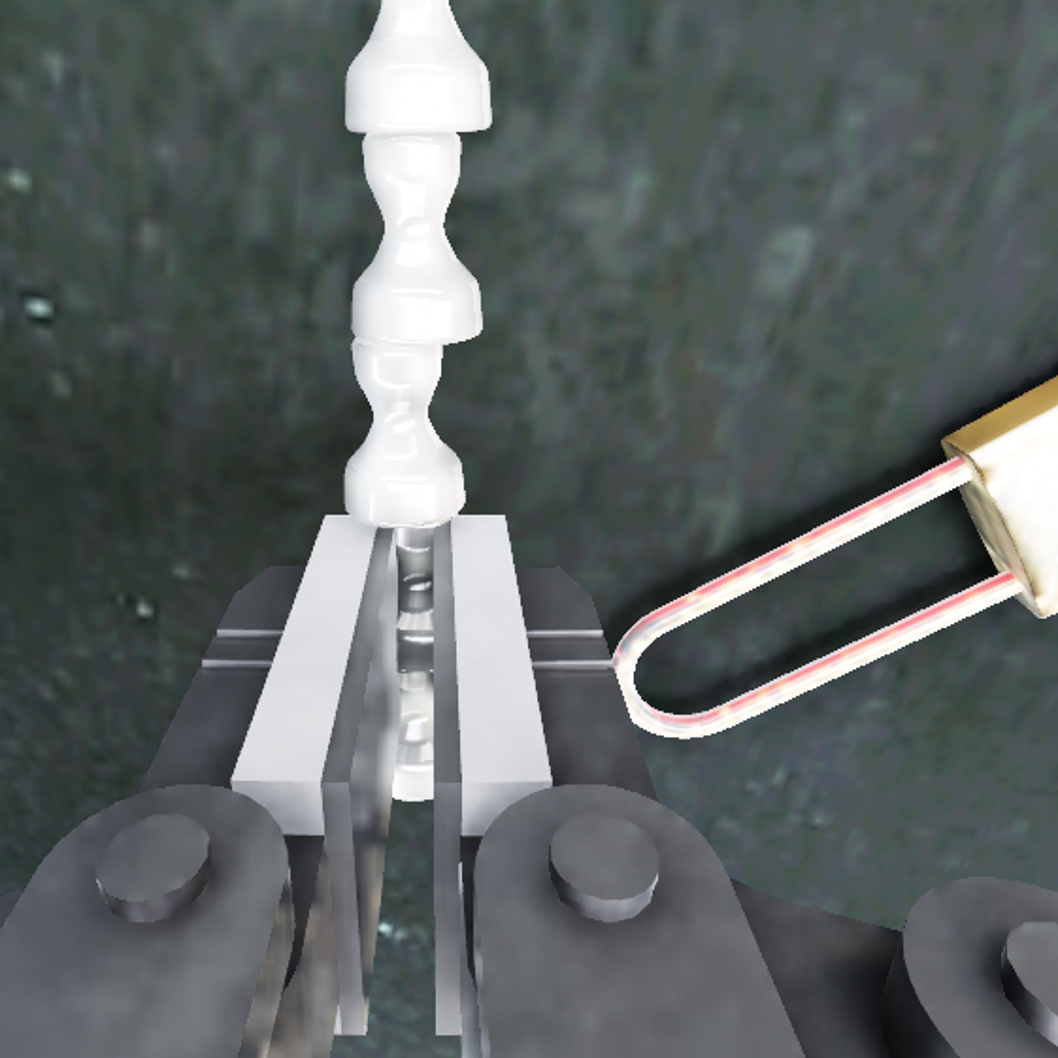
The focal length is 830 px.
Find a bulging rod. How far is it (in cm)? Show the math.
Position in the image: (419, 478)
Opposite edges: (353, 333), (479, 333)
Size in pixels = 479 - 353 = 126 px
Physical size ≈ 1.0 cm
Distance from the camera = focal length * physical size / size in pixels = 830 * 1.0 / 126 = 6.6 cm
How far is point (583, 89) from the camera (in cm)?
11.7
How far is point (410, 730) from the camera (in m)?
0.084
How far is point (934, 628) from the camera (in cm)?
14.5
